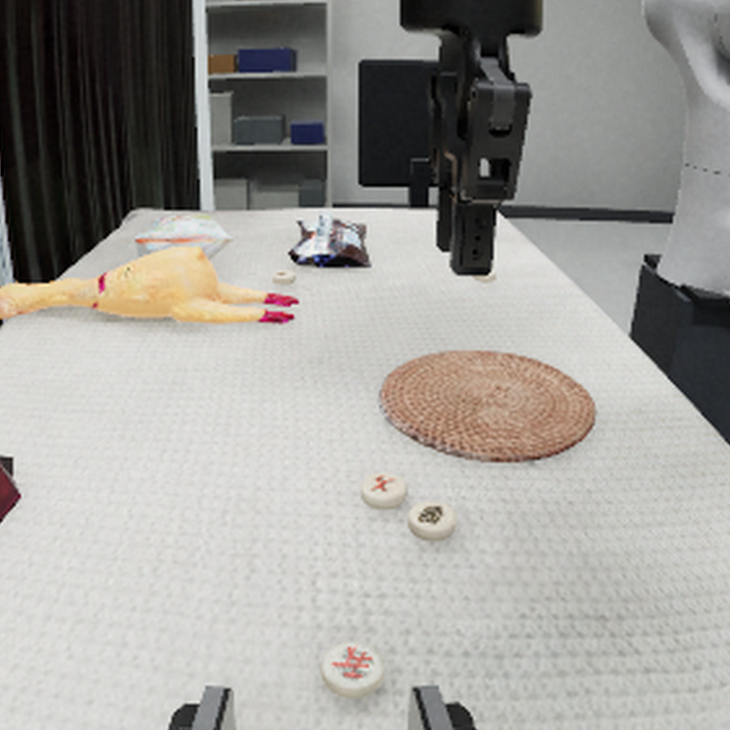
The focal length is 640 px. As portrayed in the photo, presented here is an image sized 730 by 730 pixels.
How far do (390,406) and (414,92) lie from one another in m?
1.692

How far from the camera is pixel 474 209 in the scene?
0.998 ft

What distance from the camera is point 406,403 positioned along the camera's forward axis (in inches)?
17.44

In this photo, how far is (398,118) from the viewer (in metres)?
1.910

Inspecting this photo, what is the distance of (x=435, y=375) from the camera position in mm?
482

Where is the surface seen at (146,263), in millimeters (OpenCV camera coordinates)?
(-200, -91, 555)

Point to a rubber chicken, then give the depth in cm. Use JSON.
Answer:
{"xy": [149, 294], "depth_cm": 55.4}

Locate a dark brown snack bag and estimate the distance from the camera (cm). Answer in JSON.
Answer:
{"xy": [320, 237], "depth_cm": 73.7}

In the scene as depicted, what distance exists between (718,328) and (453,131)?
54.6 centimetres

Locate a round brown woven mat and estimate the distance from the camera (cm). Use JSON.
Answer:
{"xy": [497, 409], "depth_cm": 43.8}

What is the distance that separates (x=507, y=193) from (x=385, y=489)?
17.1cm

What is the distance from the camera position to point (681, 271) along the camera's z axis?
0.692m

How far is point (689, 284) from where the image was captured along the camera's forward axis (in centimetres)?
68.4

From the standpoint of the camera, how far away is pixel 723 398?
72.2cm

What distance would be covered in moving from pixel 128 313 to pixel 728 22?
0.708 m

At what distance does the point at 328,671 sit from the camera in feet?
0.777

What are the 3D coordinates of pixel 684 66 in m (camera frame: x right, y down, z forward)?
(0.381, -0.336, 0.622)
